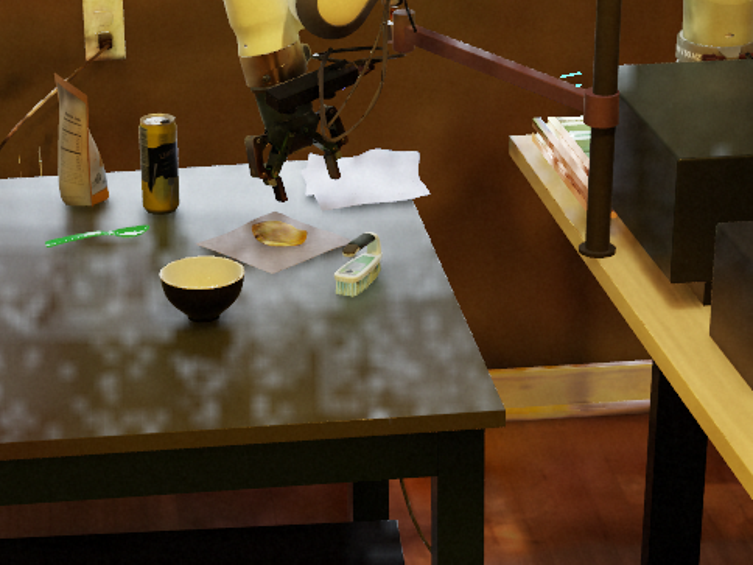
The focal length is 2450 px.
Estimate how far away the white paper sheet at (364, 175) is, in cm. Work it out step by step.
Real size ≈ 17.8 cm
Opposite edges: (306, 183), (418, 169)
Size in pixels = √((418 − 306)² + (183 − 169)²) = 113 px
Depth = focal length × real size / size in pixels = 2450 × 17.8 / 113 = 385.9 cm
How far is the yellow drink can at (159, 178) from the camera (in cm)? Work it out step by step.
Real size ≈ 15.2 cm
Opposite edges: (157, 113), (161, 214)
Size in pixels = √((161 − 157)² + (214 − 113)²) = 101 px
Depth = focal length × real size / size in pixels = 2450 × 15.2 / 101 = 368.7 cm
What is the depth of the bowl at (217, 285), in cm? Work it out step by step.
Real size ≈ 10.4 cm
Opposite edges: (163, 289), (241, 289)
Size in pixels = 241 − 163 = 78 px
Depth = focal length × real size / size in pixels = 2450 × 10.4 / 78 = 326.7 cm
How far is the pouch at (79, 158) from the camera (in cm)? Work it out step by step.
Real size ≈ 18.8 cm
Opposite edges: (68, 82), (86, 205)
Size in pixels = √((86 − 68)² + (205 − 82)²) = 124 px
Depth = focal length × real size / size in pixels = 2450 × 18.8 / 124 = 371.5 cm
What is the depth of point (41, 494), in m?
3.049
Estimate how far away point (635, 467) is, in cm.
450.1
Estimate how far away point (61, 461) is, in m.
3.036
